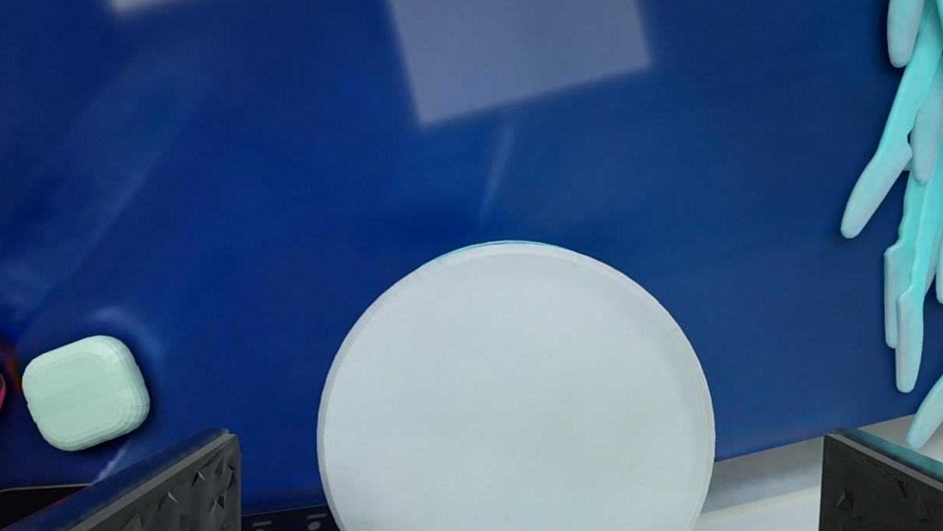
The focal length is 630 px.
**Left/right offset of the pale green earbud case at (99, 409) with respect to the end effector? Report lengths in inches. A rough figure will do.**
Something like 7 in left.

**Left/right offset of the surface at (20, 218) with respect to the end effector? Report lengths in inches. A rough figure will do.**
Something like 8 in left.

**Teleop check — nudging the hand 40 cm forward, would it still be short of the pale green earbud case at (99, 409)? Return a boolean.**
False

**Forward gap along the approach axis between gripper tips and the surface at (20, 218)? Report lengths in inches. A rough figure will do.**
Close to 7 in.

